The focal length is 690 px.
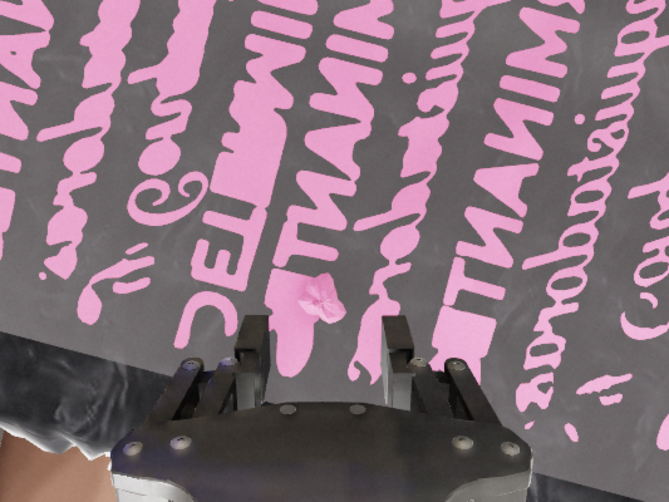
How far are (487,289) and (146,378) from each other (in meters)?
0.125

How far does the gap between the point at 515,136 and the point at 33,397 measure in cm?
19.4

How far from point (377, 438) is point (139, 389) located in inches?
5.00

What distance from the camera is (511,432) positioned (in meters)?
0.150

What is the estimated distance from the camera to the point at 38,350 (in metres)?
0.246

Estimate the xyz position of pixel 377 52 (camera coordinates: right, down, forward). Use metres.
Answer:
(0.015, -0.068, 0.237)

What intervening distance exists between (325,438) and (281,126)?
0.124 meters

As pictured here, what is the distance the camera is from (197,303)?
0.797 ft

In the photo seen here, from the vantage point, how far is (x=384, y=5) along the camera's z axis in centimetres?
23.6

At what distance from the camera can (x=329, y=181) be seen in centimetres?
24.0

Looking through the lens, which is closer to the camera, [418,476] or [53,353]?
[418,476]

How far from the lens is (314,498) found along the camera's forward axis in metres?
0.131

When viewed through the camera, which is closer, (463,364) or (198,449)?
(198,449)

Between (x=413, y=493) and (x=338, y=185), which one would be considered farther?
(x=338, y=185)

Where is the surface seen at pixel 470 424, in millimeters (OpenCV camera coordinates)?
(30, 38, 153)

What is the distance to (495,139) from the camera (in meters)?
0.239

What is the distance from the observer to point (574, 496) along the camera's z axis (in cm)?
25.0
